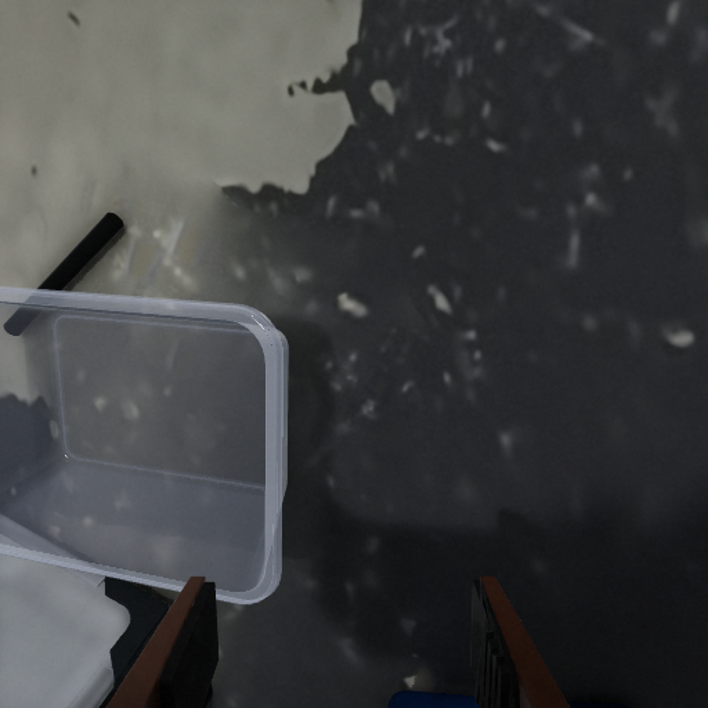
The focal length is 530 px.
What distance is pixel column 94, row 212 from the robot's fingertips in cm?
21.0
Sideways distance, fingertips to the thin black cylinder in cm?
left by 11.1
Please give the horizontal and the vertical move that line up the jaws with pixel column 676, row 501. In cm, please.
right by 13.3 / up by 0.5
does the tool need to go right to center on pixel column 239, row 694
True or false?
false
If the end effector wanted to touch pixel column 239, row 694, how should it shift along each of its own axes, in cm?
left by 5.9 / down by 13.4 / forward by 11.6
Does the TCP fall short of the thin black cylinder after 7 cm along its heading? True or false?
true
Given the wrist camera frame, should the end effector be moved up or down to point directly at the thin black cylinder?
up
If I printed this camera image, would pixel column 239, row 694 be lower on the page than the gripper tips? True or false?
true
